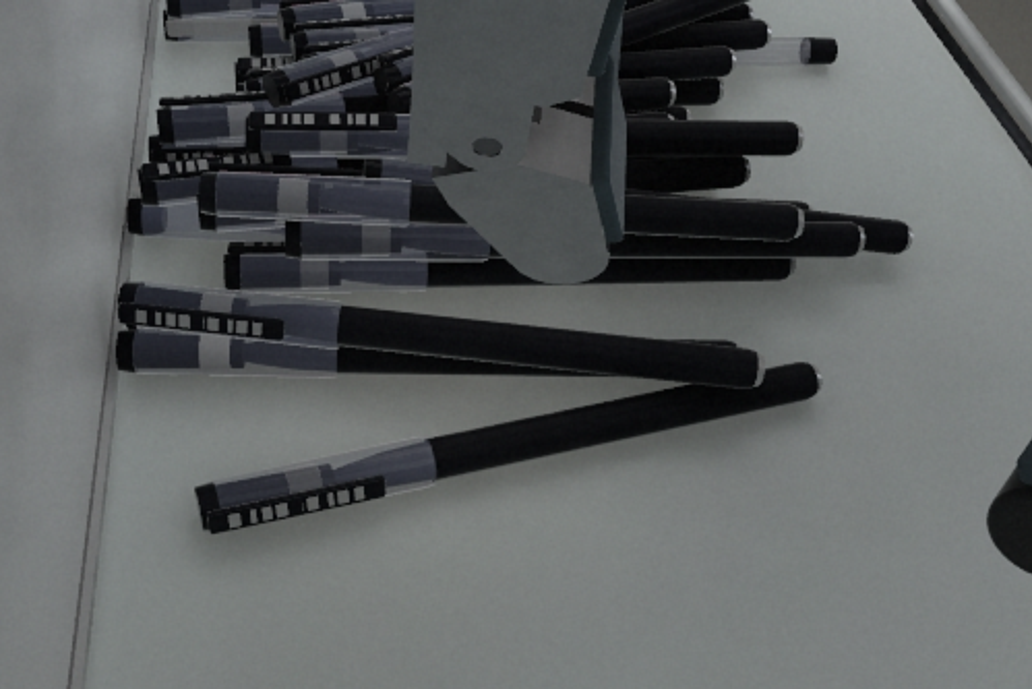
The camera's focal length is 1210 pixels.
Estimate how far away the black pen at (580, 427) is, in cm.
28.1
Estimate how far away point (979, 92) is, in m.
0.413
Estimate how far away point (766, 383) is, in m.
0.288
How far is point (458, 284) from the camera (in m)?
0.313
